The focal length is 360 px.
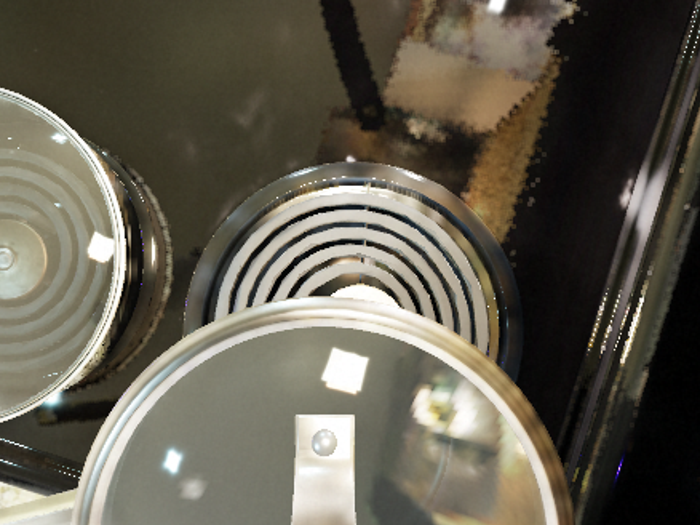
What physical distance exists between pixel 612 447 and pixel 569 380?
0.047 meters

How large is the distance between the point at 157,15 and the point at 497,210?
0.275 meters

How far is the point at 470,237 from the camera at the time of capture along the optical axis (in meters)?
0.266

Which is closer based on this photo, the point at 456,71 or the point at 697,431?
the point at 697,431

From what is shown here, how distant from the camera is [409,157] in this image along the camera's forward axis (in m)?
0.268

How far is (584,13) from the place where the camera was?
29.1 centimetres

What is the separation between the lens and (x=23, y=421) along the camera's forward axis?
22.1 cm

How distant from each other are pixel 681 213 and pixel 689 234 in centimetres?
1.6

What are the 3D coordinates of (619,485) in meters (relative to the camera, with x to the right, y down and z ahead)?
(0.169, 0.145, 0.236)

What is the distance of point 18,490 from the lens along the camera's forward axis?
263 mm

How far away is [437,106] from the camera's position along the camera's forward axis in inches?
10.77

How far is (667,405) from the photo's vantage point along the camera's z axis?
23.2 centimetres

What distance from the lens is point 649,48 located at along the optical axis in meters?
0.294

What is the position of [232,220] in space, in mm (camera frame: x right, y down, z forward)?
(-84, -27, 248)

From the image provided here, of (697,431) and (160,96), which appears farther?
(160,96)

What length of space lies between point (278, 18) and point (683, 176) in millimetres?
300

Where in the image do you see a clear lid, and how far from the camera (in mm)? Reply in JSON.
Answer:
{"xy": [2, 253], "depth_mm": 183}
